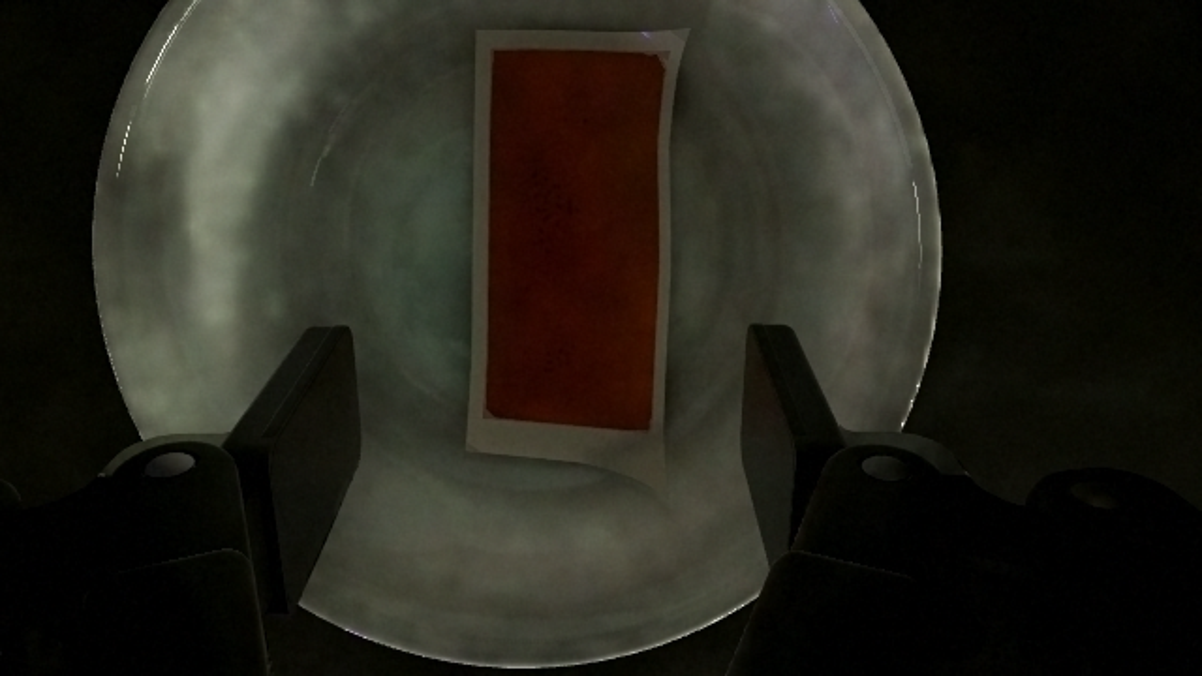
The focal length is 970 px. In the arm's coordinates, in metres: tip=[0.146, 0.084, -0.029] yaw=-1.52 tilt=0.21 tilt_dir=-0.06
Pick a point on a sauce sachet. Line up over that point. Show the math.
Sauce sachet: pixel (532, 216)
Where the gripper would land: (556, 334)
Gap right in the image ~ -0.005 m
Gap up in the image ~ 0.021 m
Image right, in the arm's axes = (cos(yaw), sin(yaw)) = (cos(-1.52), sin(-1.52)) = (0.051, -0.999)
Image up, in the arm's axes = (-sin(yaw), cos(yaw)) = (0.999, 0.051)
Move = gap right * image right + gap up * image up = -0.005 * (0.051, -0.999) + 0.021 * (0.999, 0.051) = (0.021, 0.006) m
New position = tip + move = (0.146, 0.084) + (0.021, 0.006) = (0.167, 0.090) m
Length of the move = sqrt(0.021**2 + 0.006**2) = 0.022 m
Lined up to begin with (within 0.02 m)? 0.022 >= 0.02, so no
